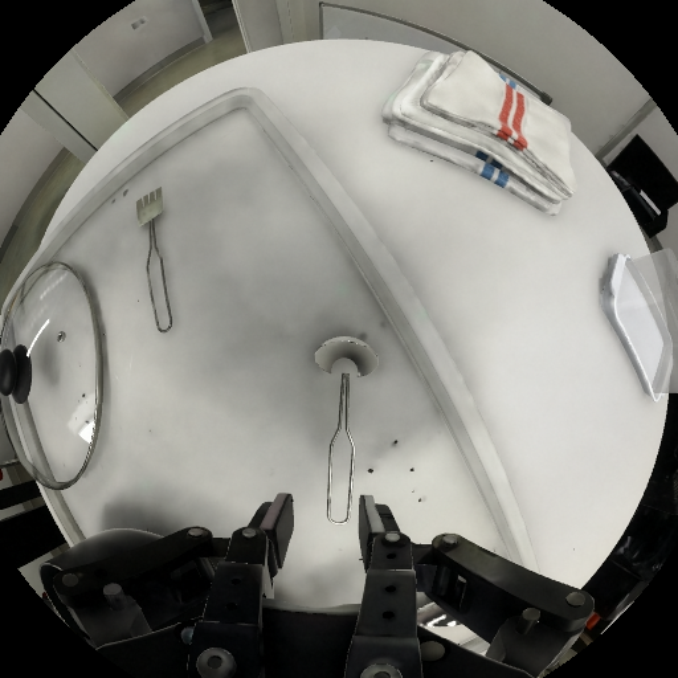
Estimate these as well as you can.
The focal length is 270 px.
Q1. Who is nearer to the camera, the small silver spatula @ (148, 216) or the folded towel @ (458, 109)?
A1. folded towel

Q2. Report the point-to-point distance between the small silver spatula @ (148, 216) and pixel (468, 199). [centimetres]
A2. 27.3

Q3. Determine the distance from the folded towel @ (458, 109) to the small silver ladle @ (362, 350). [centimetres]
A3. 20.1

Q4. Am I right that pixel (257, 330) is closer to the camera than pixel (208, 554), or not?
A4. no

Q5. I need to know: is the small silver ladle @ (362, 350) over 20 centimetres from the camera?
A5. no

